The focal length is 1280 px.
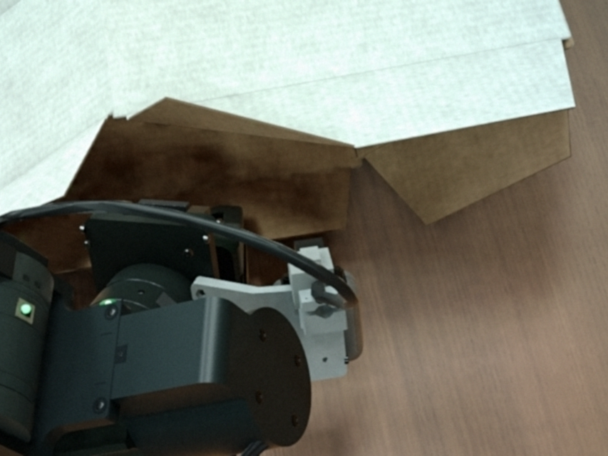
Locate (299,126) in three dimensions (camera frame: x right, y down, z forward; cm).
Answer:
(-0.2, -5.0, 63.3)

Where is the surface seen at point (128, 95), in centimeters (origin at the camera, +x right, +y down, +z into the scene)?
(-9.1, -6.8, 65.8)

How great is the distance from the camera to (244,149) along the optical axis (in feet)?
2.443

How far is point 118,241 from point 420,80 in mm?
175

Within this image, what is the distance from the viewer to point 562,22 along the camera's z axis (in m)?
0.677

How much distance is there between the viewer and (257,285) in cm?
70.5

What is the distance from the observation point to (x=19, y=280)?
19.45 inches

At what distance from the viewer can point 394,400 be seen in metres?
0.672

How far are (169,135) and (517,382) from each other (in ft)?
0.810

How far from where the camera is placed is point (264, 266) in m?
0.711

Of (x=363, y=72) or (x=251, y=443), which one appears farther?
(x=363, y=72)

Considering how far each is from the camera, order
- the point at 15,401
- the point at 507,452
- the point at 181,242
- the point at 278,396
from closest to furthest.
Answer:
the point at 15,401, the point at 278,396, the point at 181,242, the point at 507,452

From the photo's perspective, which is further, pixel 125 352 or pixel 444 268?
pixel 444 268

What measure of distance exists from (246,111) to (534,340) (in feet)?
0.649

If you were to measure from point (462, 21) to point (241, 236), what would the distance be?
23.7 cm

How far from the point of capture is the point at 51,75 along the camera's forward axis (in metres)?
0.697

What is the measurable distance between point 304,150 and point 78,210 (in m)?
0.247

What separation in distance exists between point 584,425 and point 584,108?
0.652 feet

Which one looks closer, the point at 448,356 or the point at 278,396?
the point at 278,396

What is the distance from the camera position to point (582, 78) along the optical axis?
0.770 metres

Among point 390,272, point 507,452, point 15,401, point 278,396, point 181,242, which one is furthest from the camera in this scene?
point 390,272

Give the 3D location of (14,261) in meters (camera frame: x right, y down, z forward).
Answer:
(-0.112, 0.013, 0.494)

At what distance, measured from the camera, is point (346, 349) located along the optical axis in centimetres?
61.8
